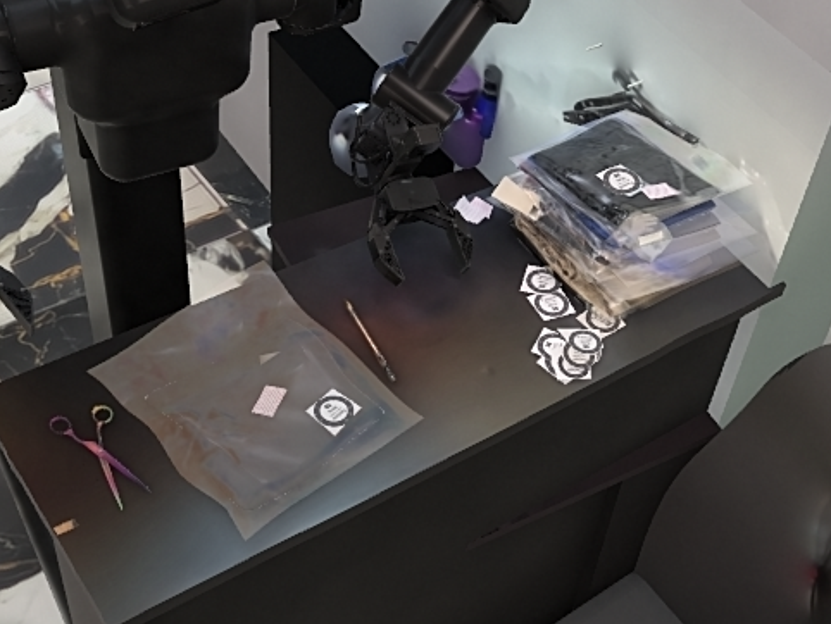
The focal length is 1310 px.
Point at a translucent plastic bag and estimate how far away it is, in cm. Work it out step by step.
Pixel: (235, 393)
Edge pixels: (176, 466), (326, 329)
Apparent span = √((326 − 176)² + (466 − 329)²) = 203 px
True span ≈ 28.1 cm
Depth = focal length × true span / apparent span = 1310 × 28.1 / 203 = 181.3 cm
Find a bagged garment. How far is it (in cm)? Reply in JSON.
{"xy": [623, 161], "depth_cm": 198.1}
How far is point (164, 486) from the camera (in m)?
1.62
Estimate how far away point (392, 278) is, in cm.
185.5
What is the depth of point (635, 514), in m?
2.29
